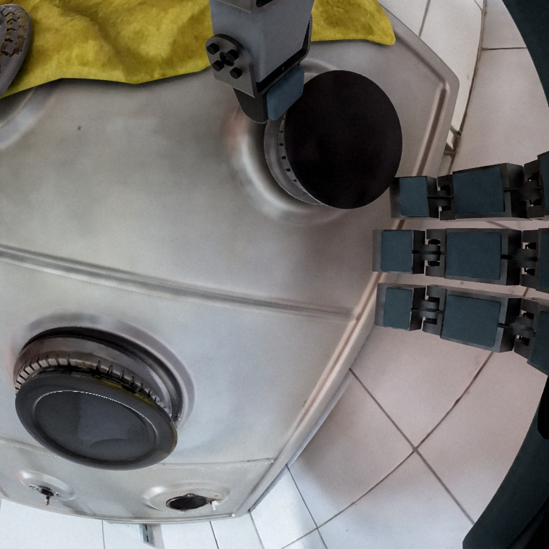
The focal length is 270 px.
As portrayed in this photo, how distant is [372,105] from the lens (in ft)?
0.384

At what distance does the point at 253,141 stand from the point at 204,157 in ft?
0.097

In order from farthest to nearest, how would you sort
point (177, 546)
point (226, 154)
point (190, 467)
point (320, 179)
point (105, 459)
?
point (177, 546) > point (190, 467) > point (105, 459) > point (226, 154) > point (320, 179)

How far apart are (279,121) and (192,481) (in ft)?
1.293

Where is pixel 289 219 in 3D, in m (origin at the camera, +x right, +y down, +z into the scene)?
(0.010, -0.036, 0.175)

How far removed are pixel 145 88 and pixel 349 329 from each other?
240 mm

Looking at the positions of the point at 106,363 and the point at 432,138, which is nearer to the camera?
the point at 106,363

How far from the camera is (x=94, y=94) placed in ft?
0.336

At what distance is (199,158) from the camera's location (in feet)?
0.463

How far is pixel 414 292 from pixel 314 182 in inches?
3.12

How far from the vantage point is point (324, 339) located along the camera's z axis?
9.20 inches

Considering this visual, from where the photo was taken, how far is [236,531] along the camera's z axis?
0.354 m

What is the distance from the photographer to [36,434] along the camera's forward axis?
0.421 ft

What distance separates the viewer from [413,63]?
0.154 metres

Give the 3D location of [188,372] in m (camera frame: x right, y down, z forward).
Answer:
(-0.068, 0.078, 0.199)

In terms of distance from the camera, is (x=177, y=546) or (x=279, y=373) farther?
(x=177, y=546)

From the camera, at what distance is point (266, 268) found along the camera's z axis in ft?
0.611
